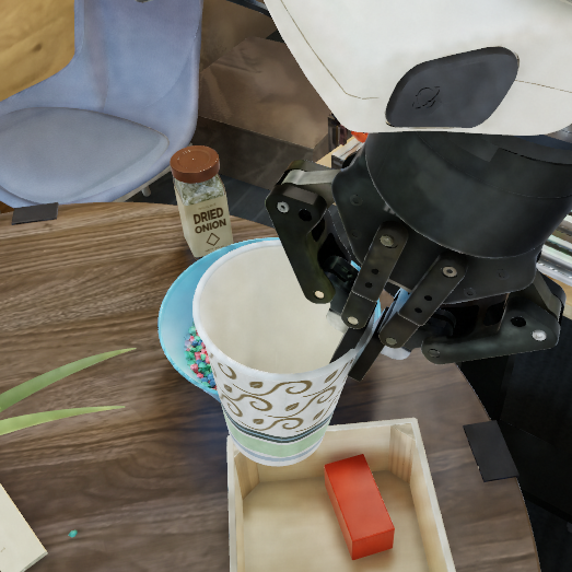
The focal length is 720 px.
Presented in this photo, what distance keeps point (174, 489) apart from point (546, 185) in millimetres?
401

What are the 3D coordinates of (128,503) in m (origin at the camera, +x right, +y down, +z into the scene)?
(-0.115, 0.159, 0.526)

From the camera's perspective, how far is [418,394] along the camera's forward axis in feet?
1.91

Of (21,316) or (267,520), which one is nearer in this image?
(267,520)

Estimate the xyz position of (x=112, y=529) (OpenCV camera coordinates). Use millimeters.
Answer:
(-124, 173, 512)

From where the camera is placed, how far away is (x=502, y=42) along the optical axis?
158mm

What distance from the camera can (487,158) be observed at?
0.21 meters

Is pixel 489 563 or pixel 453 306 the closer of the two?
pixel 453 306

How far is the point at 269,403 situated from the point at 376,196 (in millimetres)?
128

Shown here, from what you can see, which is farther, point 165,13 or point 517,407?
point 165,13

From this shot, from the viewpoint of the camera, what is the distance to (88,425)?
1.893ft

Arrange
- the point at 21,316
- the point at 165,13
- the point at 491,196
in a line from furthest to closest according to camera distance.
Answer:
the point at 165,13 → the point at 21,316 → the point at 491,196

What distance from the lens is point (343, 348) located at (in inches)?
13.25

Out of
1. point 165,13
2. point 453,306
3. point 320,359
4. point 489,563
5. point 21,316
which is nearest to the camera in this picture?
point 453,306

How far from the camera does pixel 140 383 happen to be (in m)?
0.60

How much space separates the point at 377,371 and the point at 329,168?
0.33 metres

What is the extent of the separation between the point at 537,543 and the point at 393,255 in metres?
1.50

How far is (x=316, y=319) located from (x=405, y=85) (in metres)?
0.26

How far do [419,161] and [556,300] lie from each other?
0.330ft

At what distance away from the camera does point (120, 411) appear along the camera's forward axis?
0.58 metres

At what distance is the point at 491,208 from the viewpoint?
0.22 meters

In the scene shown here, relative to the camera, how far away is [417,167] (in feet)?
0.73

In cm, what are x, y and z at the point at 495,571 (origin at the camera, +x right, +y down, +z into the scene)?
(13.8, 18.8, 47.7)
